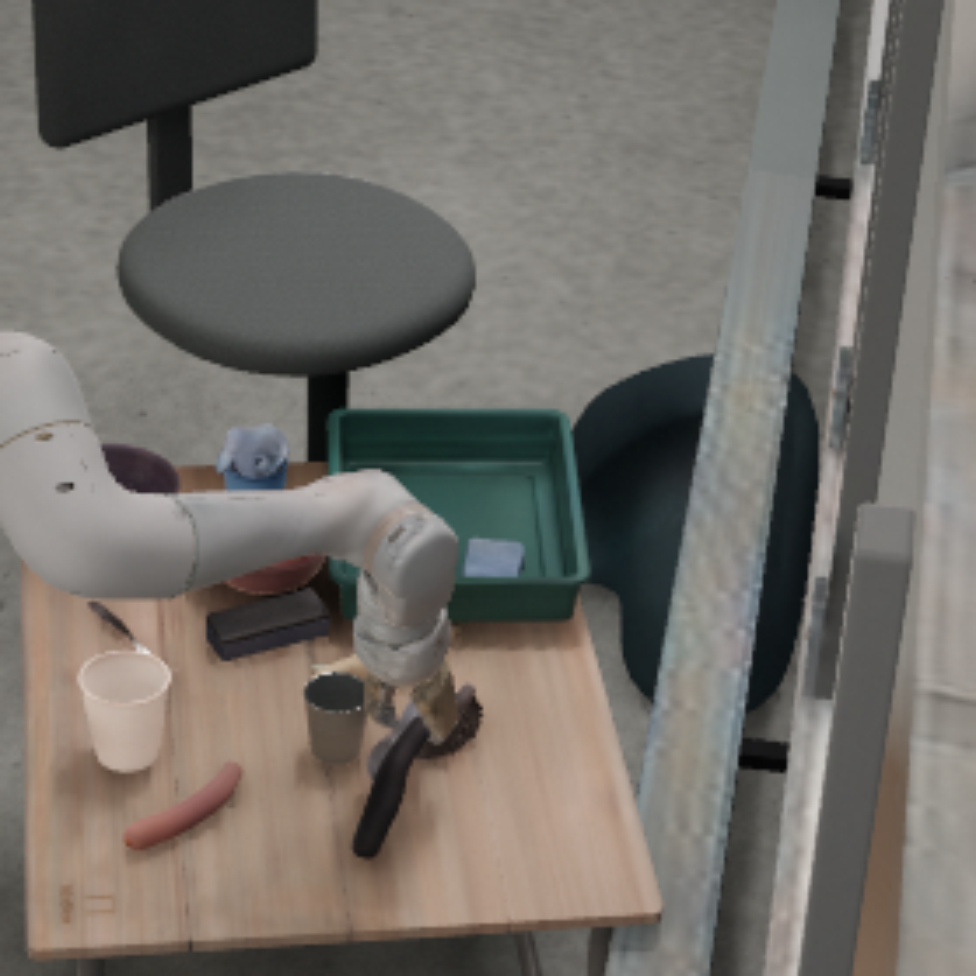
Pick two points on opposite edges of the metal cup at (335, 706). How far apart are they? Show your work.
Physical size ≈ 9.5 cm
Edges: (335, 671), (335, 766)
Apparent size = 766 - 671 = 95 px
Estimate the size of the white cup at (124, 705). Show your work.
Physical size ≈ 12.1 cm
Edges: (124, 650), (124, 773)
Apparent size = 773 - 650 = 123 px
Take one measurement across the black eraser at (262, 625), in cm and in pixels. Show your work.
Physical size ≈ 13.2 cm
Edges: (206, 640), (328, 609)
Apparent size = √((328 - 206)² + (640 - 609)²) = 126 px
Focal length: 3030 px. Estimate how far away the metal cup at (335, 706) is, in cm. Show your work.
Distance = focal length × physical size / apparent size = 3030 × 9.5 / 95 = 303.0 cm
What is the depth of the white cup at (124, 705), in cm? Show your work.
Distance = focal length × physical size / apparent size = 3030 × 12.1 / 123 = 298.1 cm
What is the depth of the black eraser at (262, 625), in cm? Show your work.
Distance = focal length × physical size / apparent size = 3030 × 13.2 / 126 = 317.4 cm
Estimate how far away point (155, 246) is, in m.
3.720
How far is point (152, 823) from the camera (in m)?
2.889
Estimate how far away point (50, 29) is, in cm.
359.7
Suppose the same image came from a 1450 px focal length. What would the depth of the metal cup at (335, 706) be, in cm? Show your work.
Distance = focal length × physical size / apparent size = 1450 × 9.5 / 95 = 145.0 cm
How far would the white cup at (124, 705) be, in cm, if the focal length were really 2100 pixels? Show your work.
Distance = focal length × physical size / apparent size = 2100 × 12.1 / 123 = 206.6 cm
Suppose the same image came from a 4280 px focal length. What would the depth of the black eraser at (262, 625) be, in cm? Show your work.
Distance = focal length × physical size / apparent size = 4280 × 13.2 / 126 = 448.4 cm
